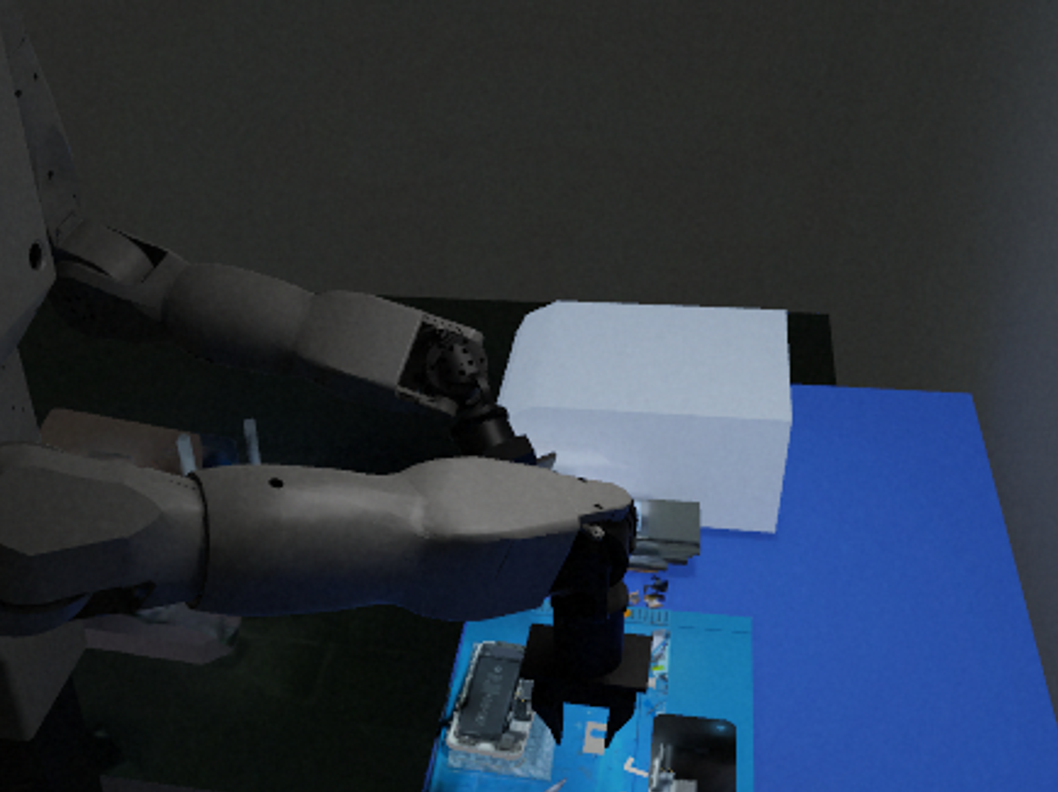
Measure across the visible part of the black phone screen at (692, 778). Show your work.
Real size: about 7.5 cm
Opposite edges: (649, 778), (736, 778)
Apparent size = 736 - 649 = 87 px
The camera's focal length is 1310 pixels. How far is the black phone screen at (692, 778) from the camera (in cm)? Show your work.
Depth = focal length * real size / apparent size = 1310 * 7.5 / 87 = 112.9 cm
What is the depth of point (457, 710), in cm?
123.5
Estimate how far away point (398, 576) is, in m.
0.913
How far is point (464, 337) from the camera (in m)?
1.298
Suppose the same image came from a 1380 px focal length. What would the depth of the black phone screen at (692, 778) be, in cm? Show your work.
Depth = focal length * real size / apparent size = 1380 * 7.5 / 87 = 119.0 cm
